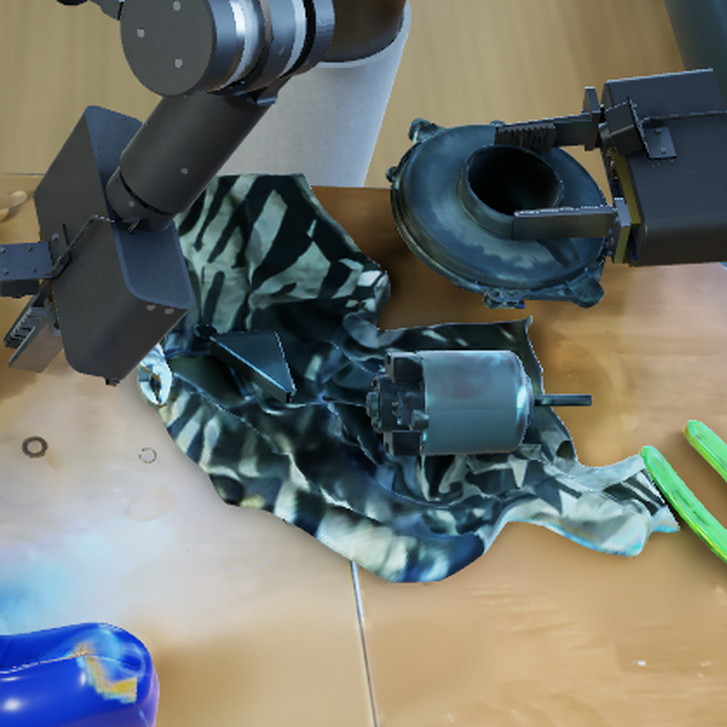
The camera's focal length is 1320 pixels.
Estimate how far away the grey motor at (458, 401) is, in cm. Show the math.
Physical size ≈ 14.9 cm
Endpoints: (366, 405), (591, 397)
Apparent size = √((591 − 366)² + (405 − 397)²) = 225 px
Depth = focal length × physical size / apparent size = 1320 × 14.9 / 225 = 87.4 cm
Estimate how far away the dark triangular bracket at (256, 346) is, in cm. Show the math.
Physical size ≈ 3.5 cm
Endpoints: (239, 372), (268, 329)
Apparent size = √((268 − 239)² + (372 − 329)²) = 52 px
Depth = focal length × physical size / apparent size = 1320 × 3.5 / 52 = 88.8 cm
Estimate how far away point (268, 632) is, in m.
0.80
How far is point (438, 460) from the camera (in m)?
0.86
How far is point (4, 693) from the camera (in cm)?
55.5
